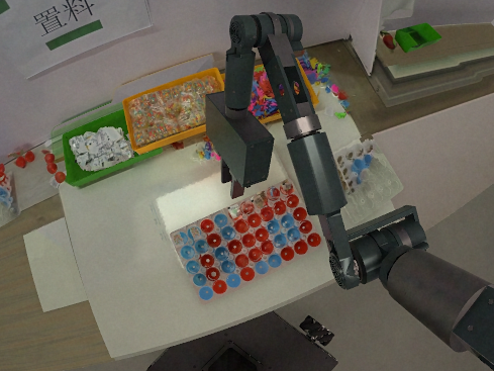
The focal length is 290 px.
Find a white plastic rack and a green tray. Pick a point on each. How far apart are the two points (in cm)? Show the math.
White plastic rack: at (356, 172), depth ≈ 66.8 cm
Green tray: at (77, 175), depth ≈ 63.4 cm
Difference in the image plane ≈ 68.1 cm
Depth difference = 66.8 - 63.4 = 3.4 cm
Straight-line distance = √(difference in the image plane² + depth difference²) = √(68.1² + 3.4²) = 68.2 cm
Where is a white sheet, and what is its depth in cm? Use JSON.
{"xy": [63, 285], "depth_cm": 56.7}
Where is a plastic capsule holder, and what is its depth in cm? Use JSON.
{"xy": [230, 290], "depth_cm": 57.8}
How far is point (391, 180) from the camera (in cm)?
68.0
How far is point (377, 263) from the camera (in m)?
0.337
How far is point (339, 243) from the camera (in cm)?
34.5
